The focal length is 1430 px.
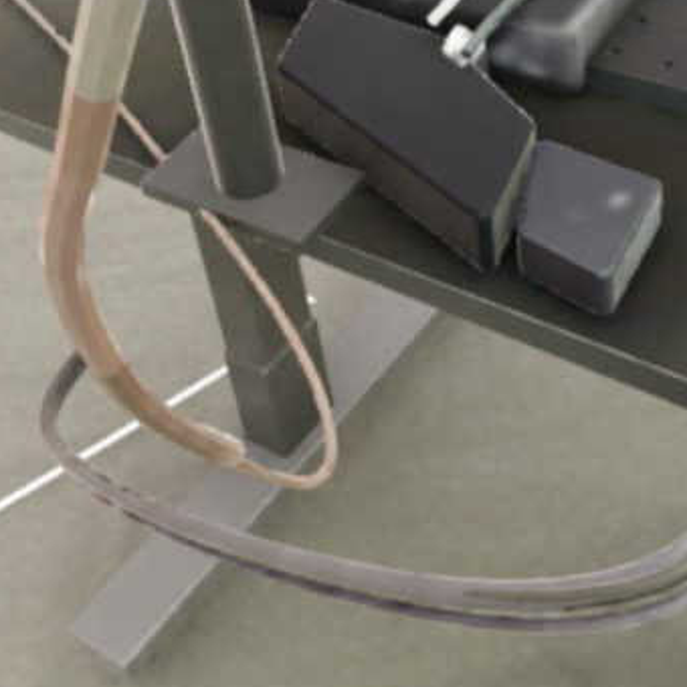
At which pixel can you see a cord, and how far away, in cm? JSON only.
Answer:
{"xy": [534, 627], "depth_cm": 51.7}

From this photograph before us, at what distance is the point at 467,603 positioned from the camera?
53.7 centimetres

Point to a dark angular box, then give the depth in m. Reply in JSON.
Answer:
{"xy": [330, 79], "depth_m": 0.624}

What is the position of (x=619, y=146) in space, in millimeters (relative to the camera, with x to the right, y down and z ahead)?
(117, -84, 615)

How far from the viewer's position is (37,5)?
0.760 m

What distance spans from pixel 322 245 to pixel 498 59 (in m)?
0.127

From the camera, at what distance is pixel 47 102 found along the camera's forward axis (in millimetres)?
695

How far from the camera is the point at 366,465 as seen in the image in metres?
1.468

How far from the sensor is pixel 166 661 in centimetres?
133.6

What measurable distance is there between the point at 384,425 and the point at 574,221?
960mm

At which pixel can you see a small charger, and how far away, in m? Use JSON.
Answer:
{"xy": [578, 243], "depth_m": 0.544}

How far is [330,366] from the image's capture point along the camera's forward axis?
1.462 meters

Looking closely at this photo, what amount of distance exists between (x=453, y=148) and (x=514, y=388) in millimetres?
953

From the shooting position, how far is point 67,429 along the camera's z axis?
155.4 cm

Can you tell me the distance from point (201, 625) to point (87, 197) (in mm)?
1277

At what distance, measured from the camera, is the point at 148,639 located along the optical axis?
1265 millimetres

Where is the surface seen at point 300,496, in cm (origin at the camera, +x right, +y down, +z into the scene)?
(-4.5, 15.4, 145.2)
